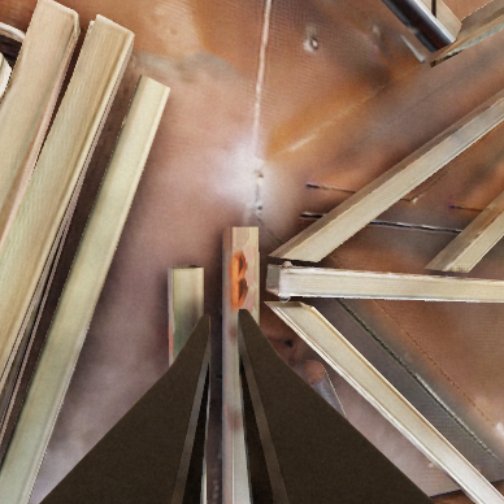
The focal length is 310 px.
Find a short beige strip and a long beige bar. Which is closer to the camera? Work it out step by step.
Short beige strip: at (476, 230), depth ≈ 17.8 cm
Long beige bar: at (98, 237), depth ≈ 10.7 cm
Depths: 10.7 < 17.8
Answer: long beige bar
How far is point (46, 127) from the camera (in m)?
0.110
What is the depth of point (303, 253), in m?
0.134
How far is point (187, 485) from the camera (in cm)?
8.1
